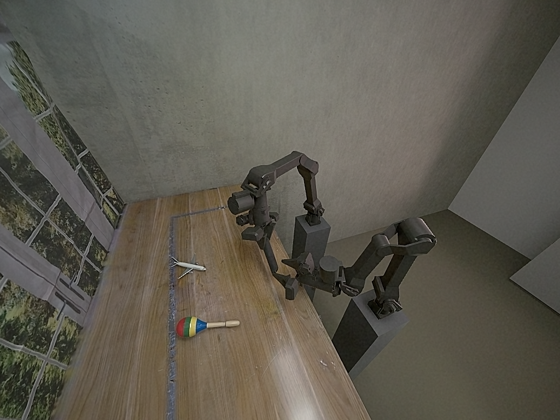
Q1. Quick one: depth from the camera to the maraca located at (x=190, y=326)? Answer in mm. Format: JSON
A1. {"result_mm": 623}

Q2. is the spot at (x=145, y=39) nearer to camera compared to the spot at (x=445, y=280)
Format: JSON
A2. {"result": true}

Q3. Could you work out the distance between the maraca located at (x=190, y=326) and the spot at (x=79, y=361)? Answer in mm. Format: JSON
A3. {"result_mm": 319}

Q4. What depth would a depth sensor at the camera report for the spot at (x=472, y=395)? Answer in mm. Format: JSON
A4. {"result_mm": 1217}

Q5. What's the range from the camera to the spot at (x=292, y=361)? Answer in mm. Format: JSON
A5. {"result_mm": 604}

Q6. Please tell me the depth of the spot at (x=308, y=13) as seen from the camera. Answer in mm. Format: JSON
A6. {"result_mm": 979}

